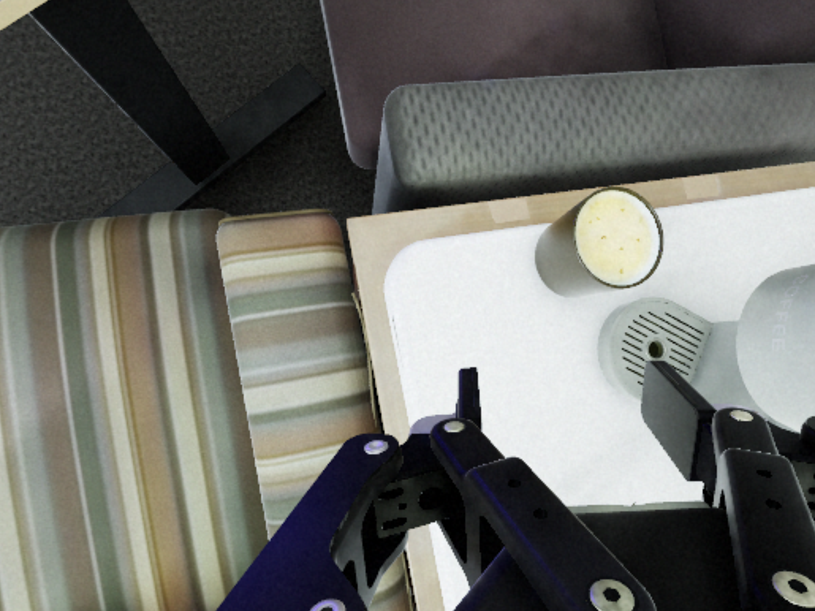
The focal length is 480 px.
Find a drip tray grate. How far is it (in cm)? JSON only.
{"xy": [657, 350], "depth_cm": 50.5}
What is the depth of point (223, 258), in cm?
49.5
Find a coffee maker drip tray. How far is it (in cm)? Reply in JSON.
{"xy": [602, 352], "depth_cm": 49.2}
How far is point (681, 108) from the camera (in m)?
0.622
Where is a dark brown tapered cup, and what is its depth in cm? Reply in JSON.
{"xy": [579, 249], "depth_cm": 40.7}
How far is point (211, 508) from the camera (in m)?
0.635
